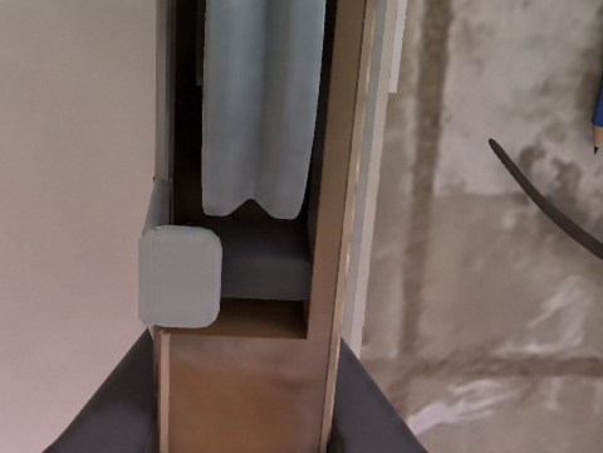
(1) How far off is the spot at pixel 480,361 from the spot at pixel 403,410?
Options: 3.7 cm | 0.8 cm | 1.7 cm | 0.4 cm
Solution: 3.7 cm
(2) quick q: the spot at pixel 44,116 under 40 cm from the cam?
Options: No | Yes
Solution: Yes
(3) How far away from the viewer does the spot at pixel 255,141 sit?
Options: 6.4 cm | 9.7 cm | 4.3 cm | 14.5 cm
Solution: 6.4 cm
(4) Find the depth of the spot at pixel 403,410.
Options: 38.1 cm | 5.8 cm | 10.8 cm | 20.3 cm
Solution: 38.1 cm
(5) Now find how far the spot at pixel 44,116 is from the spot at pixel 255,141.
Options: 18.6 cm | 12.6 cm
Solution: 18.6 cm
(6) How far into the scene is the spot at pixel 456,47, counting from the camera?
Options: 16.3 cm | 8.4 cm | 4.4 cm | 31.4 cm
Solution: 31.4 cm
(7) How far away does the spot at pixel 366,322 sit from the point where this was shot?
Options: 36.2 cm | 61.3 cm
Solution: 36.2 cm
